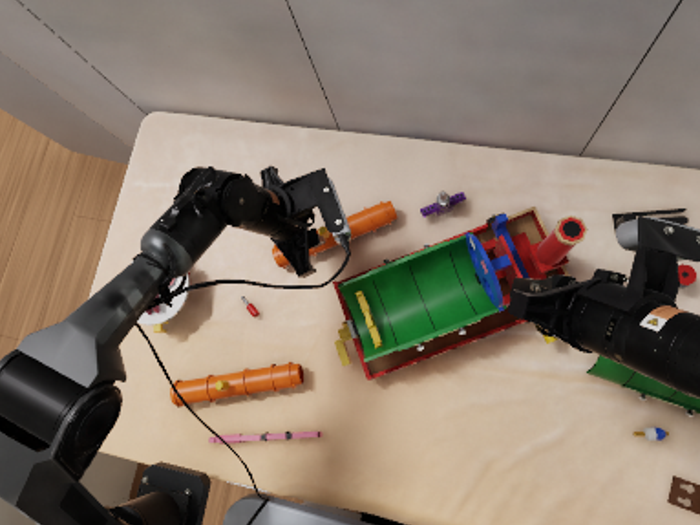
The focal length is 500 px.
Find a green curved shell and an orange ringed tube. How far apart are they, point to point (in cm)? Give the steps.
Green curved shell: at (399, 302), depth ≈ 73.5 cm
Orange ringed tube: at (216, 388), depth ≈ 75.1 cm
Gap across the image ≈ 30.0 cm
Depth gap = 75.1 − 73.5 = 1.6 cm
Total distance = √(gap across the image² + depth gap²) = √(30.0² + 1.6²) = 30.0 cm
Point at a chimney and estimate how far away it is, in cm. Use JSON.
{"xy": [574, 231], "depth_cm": 60.4}
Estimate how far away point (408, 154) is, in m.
0.851
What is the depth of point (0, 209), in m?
1.869
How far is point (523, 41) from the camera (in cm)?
57.4
